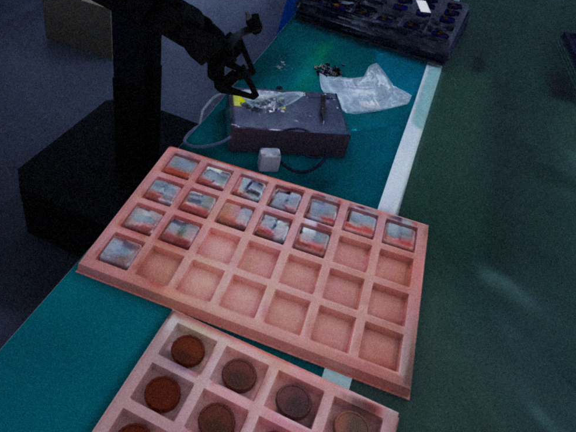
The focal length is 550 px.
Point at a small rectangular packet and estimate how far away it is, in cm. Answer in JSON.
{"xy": [353, 220], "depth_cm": 93.8}
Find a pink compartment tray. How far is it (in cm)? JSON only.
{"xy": [261, 294], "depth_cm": 81.7}
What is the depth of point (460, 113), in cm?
128.4
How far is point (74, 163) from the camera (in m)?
1.81
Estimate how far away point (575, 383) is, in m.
0.76
